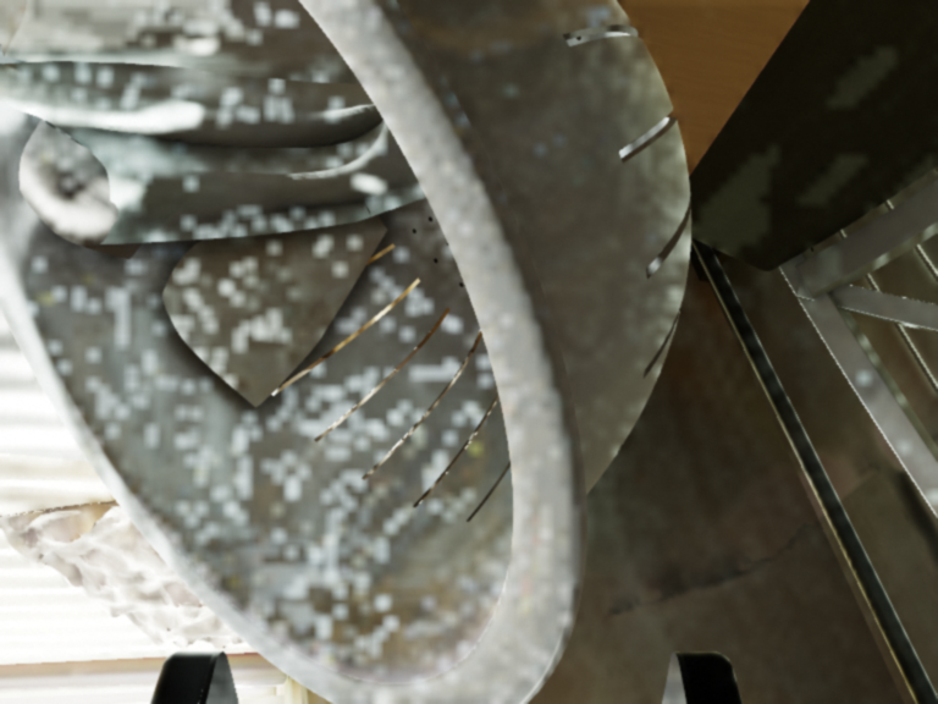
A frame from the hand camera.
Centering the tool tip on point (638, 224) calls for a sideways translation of 4.2cm to the right.
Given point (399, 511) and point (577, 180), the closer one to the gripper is point (577, 180).
